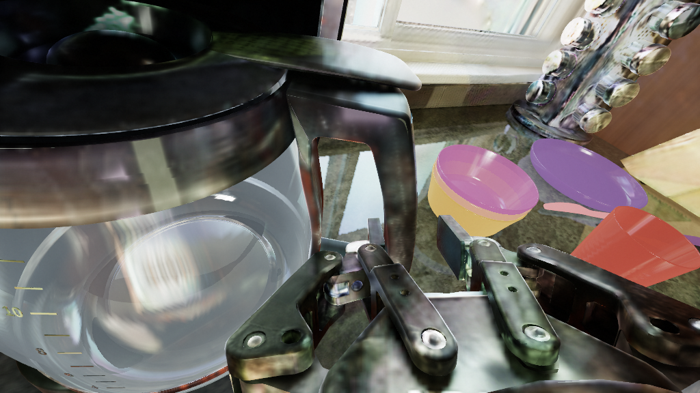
Which object has the greater depth, the surface at 524,357 or the purple plate at 609,191? Answer in a sentence.
Given the surface at 524,357 and the purple plate at 609,191, the farther one from the lens is the purple plate at 609,191.
Give me the depth of the magenta bowl at 482,174. Answer in a sentence.
The camera's distance to the magenta bowl at 482,174 comes out to 0.381 metres.
Report the point-to-point distance between the pink utensil at 581,209 and the purple plate at 609,191. Answer in a sentence.
Measured point to point, the pink utensil at 581,209 and the purple plate at 609,191 are 0.121 metres apart.
Range to the pink utensil at 581,209? Answer in a sentence.
The range from the camera to the pink utensil at 581,209 is 0.417 metres.
Which is the more distant of the yellow bowl at 485,214 and the surface at 8,64? Answer in a sentence.
Between the yellow bowl at 485,214 and the surface at 8,64, the one lying at greater depth is the yellow bowl at 485,214.
closer one? the surface at 265,133 / the surface at 483,246
Answer in a sentence.
Of the surface at 265,133 and the surface at 483,246, the lower depth value goes to the surface at 265,133.
